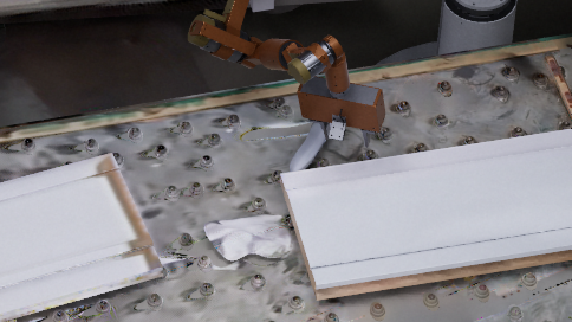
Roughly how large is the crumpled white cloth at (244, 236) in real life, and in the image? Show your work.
True span ≈ 15.9 cm
Edge pixels: (209, 239), (291, 234)
Apparent span = sqrt((291 - 209)^2 + (239 - 234)^2) = 82 px
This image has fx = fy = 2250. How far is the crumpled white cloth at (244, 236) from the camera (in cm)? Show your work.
Depth = focal length * true span / apparent span = 2250 * 15.9 / 82 = 436.3 cm
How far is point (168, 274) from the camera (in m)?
4.238
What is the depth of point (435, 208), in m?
4.270
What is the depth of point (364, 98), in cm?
421.4
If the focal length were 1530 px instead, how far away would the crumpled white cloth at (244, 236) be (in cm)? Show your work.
Depth = focal length * true span / apparent span = 1530 * 15.9 / 82 = 296.7 cm
